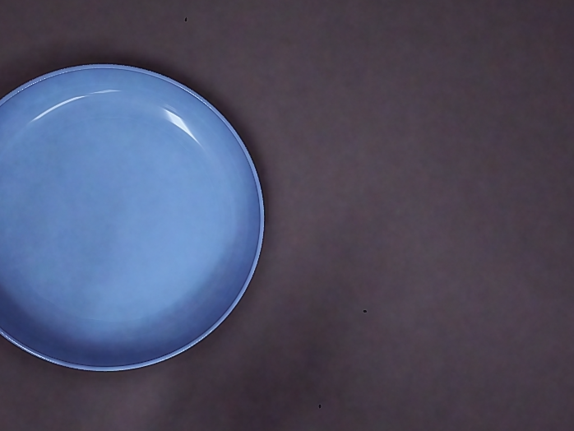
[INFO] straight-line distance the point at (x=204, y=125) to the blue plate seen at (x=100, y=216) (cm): 9.7
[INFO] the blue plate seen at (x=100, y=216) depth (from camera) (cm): 31.6
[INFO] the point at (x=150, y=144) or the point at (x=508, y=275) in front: point at (x=150, y=144)
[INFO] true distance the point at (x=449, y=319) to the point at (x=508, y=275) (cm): 7.0
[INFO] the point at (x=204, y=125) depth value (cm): 34.0
